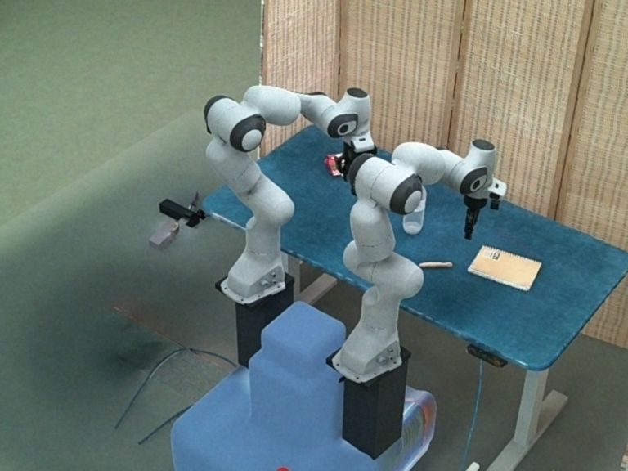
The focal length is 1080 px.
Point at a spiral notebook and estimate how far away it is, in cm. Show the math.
Position in the image: (501, 262)
Edge pixels: (475, 257), (534, 277)
Size in pixels = sqrt((534 - 475)^2 + (277 - 257)^2) = 62 px
Actual size: about 21.3 cm
Depth = focal length * actual size / size in pixels = 1080 * 21.3 / 62 = 371.0 cm
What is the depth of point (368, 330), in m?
3.229
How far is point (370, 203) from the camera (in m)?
2.889
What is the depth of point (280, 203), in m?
3.298
